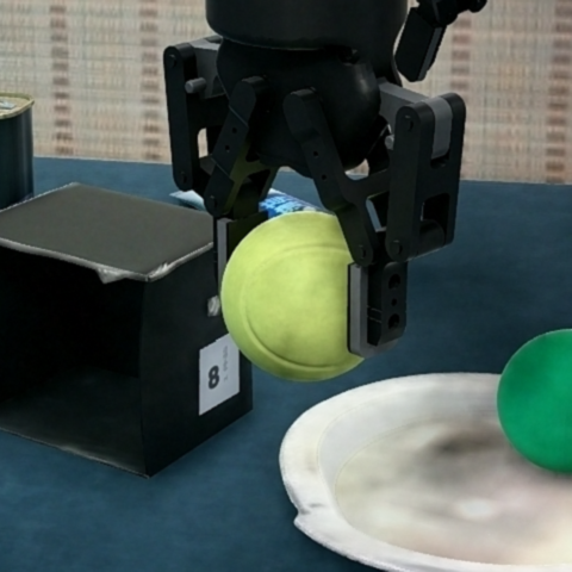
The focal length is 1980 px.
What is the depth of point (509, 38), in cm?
126.7
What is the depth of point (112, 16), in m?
1.333
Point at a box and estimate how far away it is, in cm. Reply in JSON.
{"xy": [45, 324], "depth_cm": 97.7}
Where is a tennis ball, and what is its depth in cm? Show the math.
Pixel: (280, 309)
Endpoints: (280, 214), (298, 381)
Apparent size = √((298 − 280)² + (381 − 214)²) = 168 px
True size ≈ 6.5 cm
Depth = focal length × true size / apparent size = 1980 × 6.5 / 168 = 76.6 cm
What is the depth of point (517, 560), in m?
0.804
